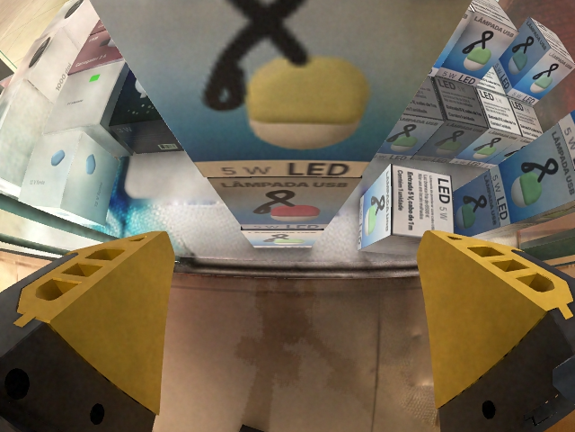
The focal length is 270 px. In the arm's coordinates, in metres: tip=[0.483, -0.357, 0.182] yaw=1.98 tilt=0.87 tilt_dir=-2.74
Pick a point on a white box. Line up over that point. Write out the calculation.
White box: pixel (56, 162)
Spot straight below the gripper: (288, 268)
Error right in the image ≈ -0.256 m
Error up in the image ≈ 0.094 m
Image right, in the arm's axes = (cos(yaw), sin(yaw)) = (cos(1.98), sin(1.98)) = (-0.398, 0.917)
Image up, in the arm's axes = (-sin(yaw), cos(yaw)) = (-0.917, -0.398)
Move = error right × image right + error up × image up = -0.256 × (-0.398, 0.917) + 0.094 × (-0.917, -0.398) = (0.016, -0.272) m
New position = tip + move = (0.483, -0.357) + (0.016, -0.272) = (0.499, -0.629) m
Length of the move = √(0.016² + (-0.272)²) = 0.272 m
Already lined up (within 0.02 m)? 0.272 ≥ 0.02, so no
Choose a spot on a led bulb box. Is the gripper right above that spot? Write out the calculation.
Led bulb box: pixel (478, 58)
Spot straight below the gripper: (288, 268)
Error right in the image ≈ 0.193 m
Error up in the image ≈ 0.190 m
Image right, in the arm's axes = (cos(yaw), sin(yaw)) = (cos(1.98), sin(1.98)) = (-0.398, 0.917)
Image up, in the arm's axes = (-sin(yaw), cos(yaw)) = (-0.917, -0.398)
Move = error right × image right + error up × image up = 0.193 × (-0.398, 0.917) + 0.190 × (-0.917, -0.398) = (-0.251, 0.101) m
New position = tip + move = (0.483, -0.357) + (-0.251, 0.101) = (0.232, -0.256) m
Length of the move = √((-0.251)² + 0.101²) = 0.271 m
Lined up (within 0.02 m)? 0.271 ≥ 0.02, so no
